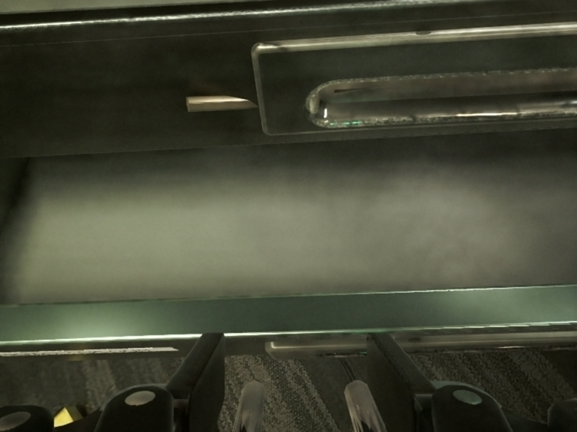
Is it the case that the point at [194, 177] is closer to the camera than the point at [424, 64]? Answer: no
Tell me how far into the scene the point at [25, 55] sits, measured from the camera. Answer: Close to 12.9 cm.
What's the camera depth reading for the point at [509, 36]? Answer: The point at [509, 36] sits about 12.5 cm away.
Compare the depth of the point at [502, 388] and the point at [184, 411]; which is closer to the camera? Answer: The point at [184, 411] is the nearer one.
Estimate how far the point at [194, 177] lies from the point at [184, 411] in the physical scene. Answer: Close to 21.3 cm.
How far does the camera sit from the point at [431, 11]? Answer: Its depth is about 11.9 cm.
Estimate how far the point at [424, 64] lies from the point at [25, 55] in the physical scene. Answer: They're about 15.4 cm apart.
